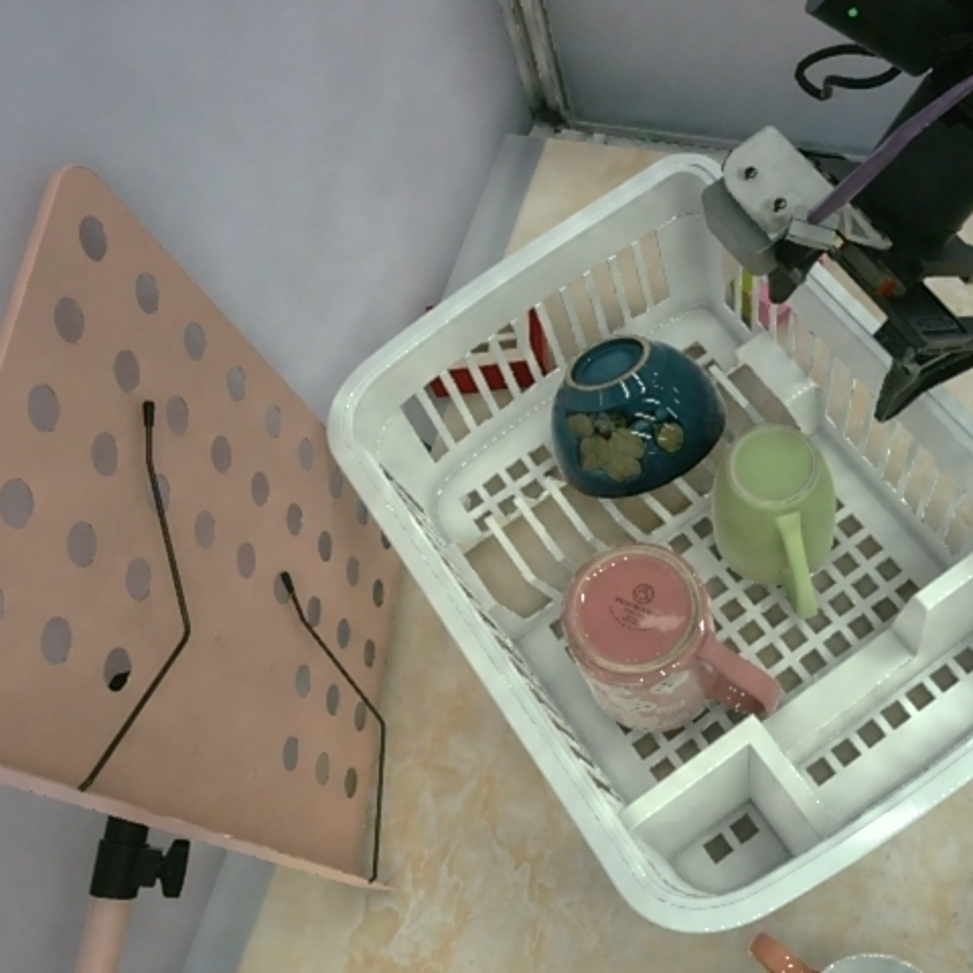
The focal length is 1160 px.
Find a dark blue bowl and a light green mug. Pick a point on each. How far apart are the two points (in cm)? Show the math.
Dark blue bowl: at (633, 438), depth ≈ 75.0 cm
Light green mug: at (779, 538), depth ≈ 72.2 cm
Difference in the image plane ≈ 11.0 cm
Depth difference = 75.0 - 72.2 = 2.8 cm
Straight-line distance = √(difference in the image plane² + depth difference²) = √(11.0² + 2.8²) = 11.4 cm
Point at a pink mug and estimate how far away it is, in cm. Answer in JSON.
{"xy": [615, 596], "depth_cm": 67.5}
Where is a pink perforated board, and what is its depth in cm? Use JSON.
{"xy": [226, 663], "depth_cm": 61.0}
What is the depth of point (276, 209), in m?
0.699
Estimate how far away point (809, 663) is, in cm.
77.7
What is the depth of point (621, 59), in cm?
99.4
